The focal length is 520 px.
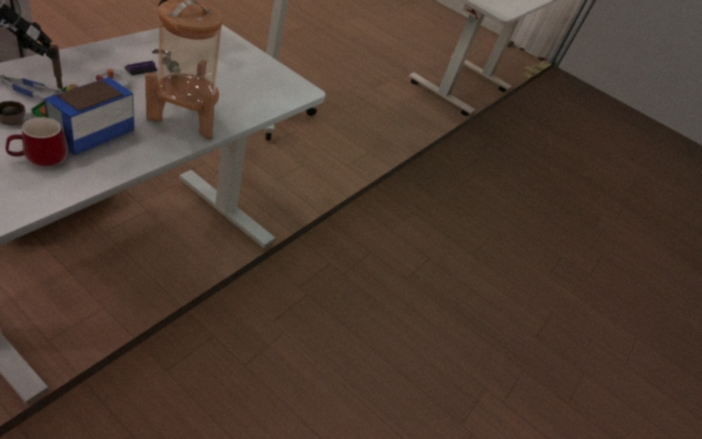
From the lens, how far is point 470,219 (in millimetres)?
2719

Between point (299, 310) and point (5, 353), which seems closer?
point (5, 353)

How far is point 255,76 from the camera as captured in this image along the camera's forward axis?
176.8 centimetres

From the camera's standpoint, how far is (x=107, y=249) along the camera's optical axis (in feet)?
6.629

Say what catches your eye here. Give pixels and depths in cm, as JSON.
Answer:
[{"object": "brown wooden dispenser stand", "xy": [153, 94], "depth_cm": 140.7}, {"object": "brown slab", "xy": [99, 87], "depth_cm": 131.5}, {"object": "case", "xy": [118, 112], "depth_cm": 133.4}, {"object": "red cup", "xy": [40, 147], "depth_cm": 119.5}, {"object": "round wooden lid", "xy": [188, 18], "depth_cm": 126.6}, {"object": "clear water dispenser jar", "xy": [194, 61], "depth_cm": 130.5}]

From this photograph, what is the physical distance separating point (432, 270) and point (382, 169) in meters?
0.709

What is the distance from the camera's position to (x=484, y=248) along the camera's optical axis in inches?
101.72

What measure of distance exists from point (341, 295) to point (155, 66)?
1.100 metres

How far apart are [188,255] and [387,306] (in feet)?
2.736

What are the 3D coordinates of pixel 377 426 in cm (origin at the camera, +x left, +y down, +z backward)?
(-9.0, 70.3, -178.5)

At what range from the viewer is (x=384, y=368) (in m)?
1.956

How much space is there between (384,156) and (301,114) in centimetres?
54.5

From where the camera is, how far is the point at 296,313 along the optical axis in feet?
6.655

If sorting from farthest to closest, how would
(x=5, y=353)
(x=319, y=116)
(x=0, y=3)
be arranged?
(x=319, y=116) > (x=5, y=353) > (x=0, y=3)

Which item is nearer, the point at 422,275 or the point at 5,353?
the point at 5,353

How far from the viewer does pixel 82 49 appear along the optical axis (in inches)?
63.94

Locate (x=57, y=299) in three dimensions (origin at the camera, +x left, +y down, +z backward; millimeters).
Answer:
(1019, 277, -1819)

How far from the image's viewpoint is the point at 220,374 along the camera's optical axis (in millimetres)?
1774
